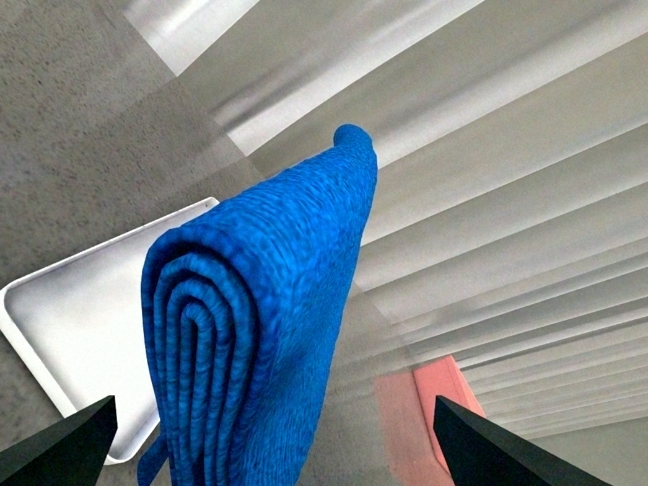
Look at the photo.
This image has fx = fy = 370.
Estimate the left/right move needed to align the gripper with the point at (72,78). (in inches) Close to 6.2 in to the left.
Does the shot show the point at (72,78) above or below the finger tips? The point at (72,78) appears above the finger tips in the shot.
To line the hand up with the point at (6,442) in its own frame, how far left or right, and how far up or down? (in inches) Shift 4.4 in to the left and 1.8 in down.
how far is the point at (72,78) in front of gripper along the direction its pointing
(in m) Still 0.213 m.
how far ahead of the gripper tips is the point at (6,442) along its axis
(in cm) Close to 4.5 cm.
